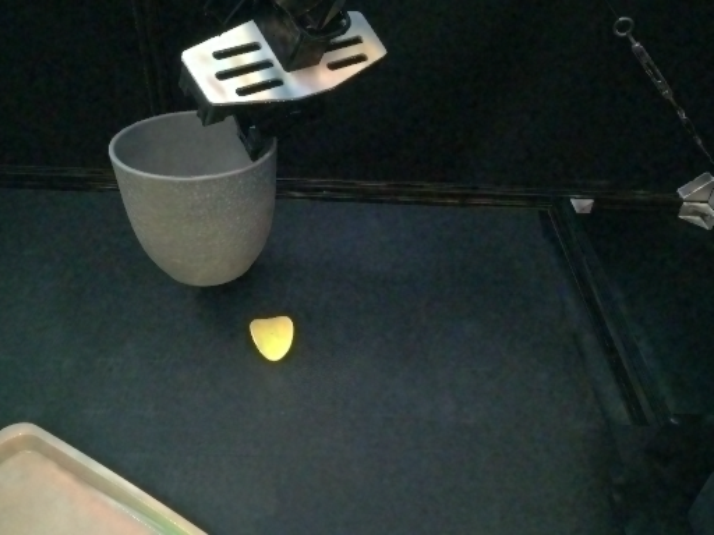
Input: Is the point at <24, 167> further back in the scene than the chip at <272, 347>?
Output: Yes.
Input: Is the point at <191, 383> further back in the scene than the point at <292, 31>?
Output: Yes.
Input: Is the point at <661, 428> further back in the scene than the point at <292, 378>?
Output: No.
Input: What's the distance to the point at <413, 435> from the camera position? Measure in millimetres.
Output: 452
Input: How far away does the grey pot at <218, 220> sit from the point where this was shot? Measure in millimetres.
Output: 455
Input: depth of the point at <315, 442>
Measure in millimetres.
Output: 445
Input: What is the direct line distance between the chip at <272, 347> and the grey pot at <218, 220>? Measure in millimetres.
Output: 118
